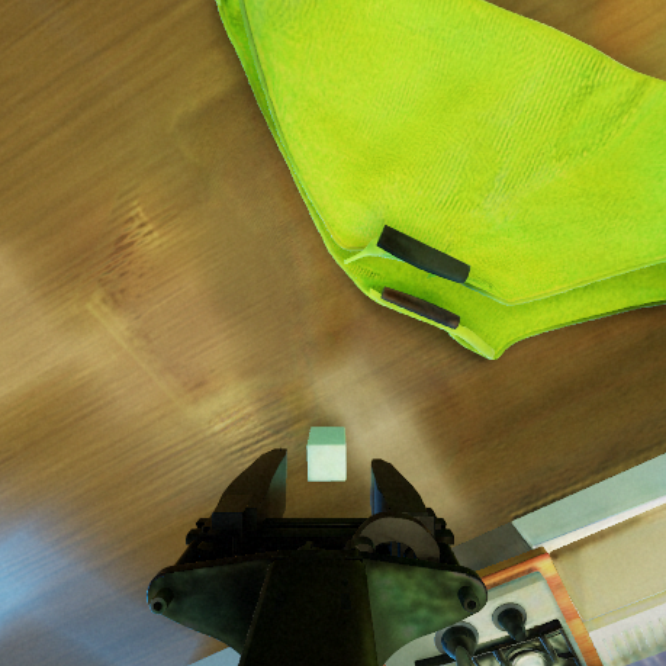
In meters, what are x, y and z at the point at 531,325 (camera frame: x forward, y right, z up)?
(0.163, 0.124, 0.003)

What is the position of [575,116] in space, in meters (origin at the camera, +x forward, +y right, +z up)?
(0.139, 0.126, 0.111)

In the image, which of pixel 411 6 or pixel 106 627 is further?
pixel 106 627

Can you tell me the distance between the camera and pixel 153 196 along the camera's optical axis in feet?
0.53

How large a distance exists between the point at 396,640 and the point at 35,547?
0.893 feet

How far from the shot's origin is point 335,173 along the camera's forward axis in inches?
5.95

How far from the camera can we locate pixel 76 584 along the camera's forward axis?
0.20m

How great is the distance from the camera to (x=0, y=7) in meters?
0.15

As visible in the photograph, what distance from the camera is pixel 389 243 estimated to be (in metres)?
0.12

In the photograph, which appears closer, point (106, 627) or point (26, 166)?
point (26, 166)

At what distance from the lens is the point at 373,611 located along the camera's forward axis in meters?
0.07

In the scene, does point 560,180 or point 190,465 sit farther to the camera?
point 190,465

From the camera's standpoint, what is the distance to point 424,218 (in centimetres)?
15.2

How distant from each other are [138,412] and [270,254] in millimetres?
138

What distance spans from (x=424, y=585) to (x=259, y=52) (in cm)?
22.4

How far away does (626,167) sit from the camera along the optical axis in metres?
0.14

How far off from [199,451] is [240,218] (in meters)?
0.15

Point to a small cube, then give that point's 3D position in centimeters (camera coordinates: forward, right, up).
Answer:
[331,454], at (15.4, 0.0, -7.3)
